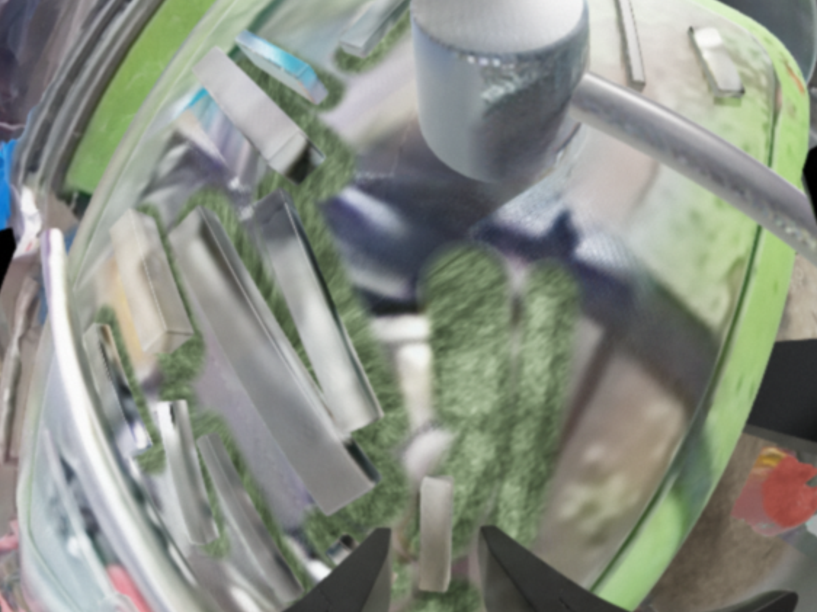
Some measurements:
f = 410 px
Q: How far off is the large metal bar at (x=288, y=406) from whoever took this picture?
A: Around 113mm
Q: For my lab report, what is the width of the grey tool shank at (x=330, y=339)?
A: Around 14mm
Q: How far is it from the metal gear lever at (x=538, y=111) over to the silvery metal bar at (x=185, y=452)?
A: Around 158mm
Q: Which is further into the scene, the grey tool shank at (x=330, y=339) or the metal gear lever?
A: The grey tool shank
